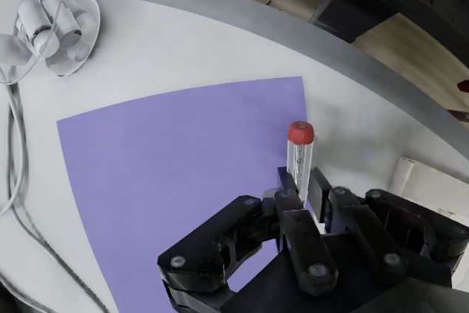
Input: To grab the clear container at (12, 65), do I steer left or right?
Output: left
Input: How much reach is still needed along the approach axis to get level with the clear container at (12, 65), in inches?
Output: 1.4
